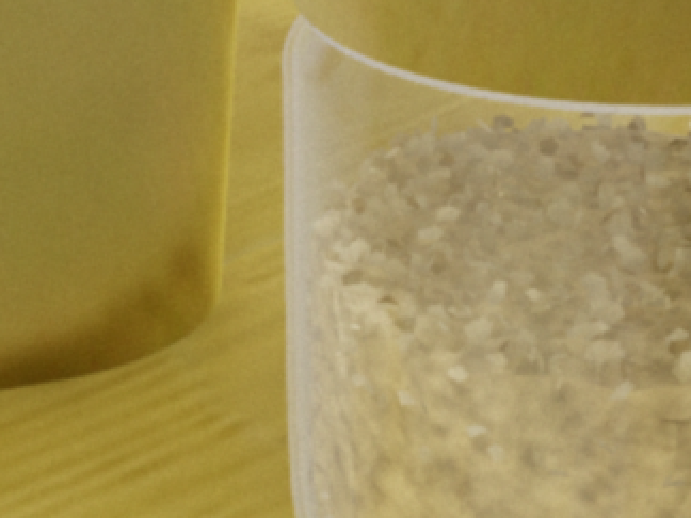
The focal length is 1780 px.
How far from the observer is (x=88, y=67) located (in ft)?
0.960

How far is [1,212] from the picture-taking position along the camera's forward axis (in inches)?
11.82

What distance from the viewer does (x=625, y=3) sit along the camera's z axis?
18.3 centimetres

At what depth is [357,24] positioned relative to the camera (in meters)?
0.200

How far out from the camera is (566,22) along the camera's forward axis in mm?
185

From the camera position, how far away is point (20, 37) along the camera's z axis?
0.285 m

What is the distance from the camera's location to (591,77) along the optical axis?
18.7cm

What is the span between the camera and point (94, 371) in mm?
324
